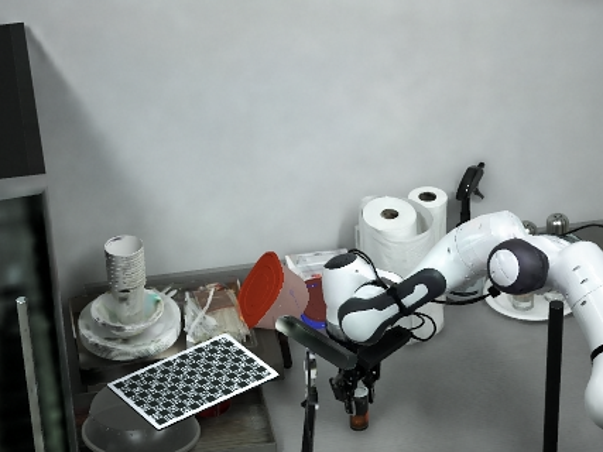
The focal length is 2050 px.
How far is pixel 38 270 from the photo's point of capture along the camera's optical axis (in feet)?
12.105

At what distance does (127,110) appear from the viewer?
4.399 meters

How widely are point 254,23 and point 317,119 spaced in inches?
10.99

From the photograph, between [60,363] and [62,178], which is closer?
[60,363]

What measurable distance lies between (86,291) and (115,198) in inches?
9.35

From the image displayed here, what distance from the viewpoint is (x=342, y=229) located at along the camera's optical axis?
465.4 centimetres

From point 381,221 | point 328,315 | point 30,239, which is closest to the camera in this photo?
point 30,239

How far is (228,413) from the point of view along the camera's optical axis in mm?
4340

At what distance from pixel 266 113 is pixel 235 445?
734mm

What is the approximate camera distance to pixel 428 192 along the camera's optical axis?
4554mm

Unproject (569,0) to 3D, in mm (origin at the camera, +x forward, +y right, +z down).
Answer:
(4451, 583, -489)

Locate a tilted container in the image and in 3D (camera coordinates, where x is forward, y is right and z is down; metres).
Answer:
(298,300), at (4.474, -0.006, 0.162)

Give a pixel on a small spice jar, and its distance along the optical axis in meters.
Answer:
(360, 424), 4.269 meters

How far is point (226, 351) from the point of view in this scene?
436.2 centimetres

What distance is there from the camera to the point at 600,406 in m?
3.600

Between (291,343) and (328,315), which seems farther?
(291,343)

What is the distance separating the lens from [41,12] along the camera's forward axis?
424.4 cm

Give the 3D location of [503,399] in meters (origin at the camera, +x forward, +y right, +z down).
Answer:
(4.360, 0.430, 0.368)

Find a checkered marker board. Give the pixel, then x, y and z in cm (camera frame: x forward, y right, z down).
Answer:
(158, 383), at (427.0, -29.7, 32.8)

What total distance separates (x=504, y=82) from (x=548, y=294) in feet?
1.641
